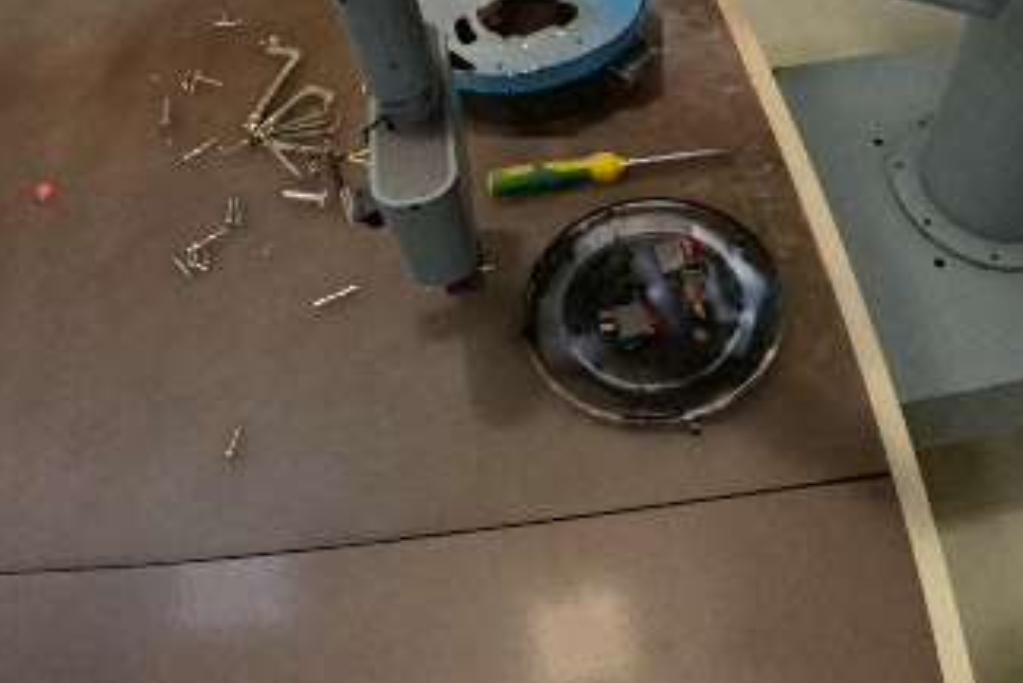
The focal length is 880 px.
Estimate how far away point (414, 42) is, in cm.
43.7
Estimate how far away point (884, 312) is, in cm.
86.2
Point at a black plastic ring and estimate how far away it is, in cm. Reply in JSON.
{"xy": [627, 61], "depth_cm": 71.8}
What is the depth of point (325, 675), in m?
0.56
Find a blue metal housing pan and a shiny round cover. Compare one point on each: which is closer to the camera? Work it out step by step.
Blue metal housing pan: at (595, 17), depth ≈ 74.5 cm
Shiny round cover: at (627, 385), depth ≈ 61.7 cm
Compare the depths: 61.7 < 74.5
Answer: shiny round cover
